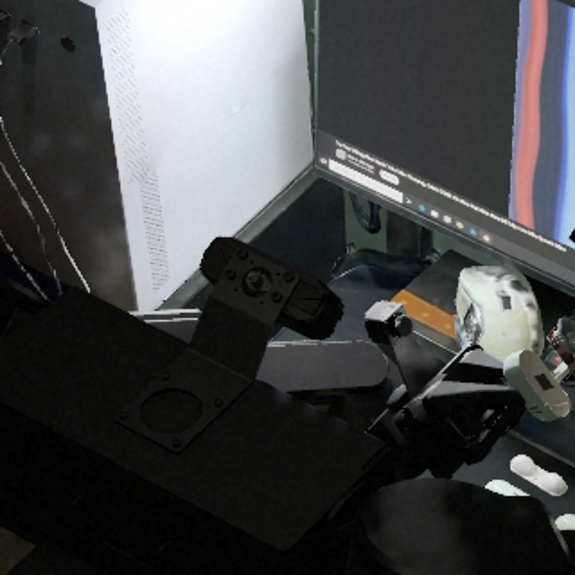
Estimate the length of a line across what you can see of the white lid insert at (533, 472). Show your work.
Real span ≈ 5.3 cm
Opposite edges: (513, 460), (565, 491)
Apparent span = √((565 - 513)² + (491 - 460)²) = 61 px
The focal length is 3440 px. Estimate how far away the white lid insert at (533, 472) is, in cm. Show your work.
Distance = focal length × real span / apparent span = 3440 × 5.3 / 61 = 298.9 cm
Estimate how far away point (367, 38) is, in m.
2.851
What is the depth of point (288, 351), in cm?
271.9
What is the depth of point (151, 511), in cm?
214.7
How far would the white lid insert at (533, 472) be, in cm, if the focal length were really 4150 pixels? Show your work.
Distance = focal length × real span / apparent span = 4150 × 5.3 / 61 = 360.6 cm
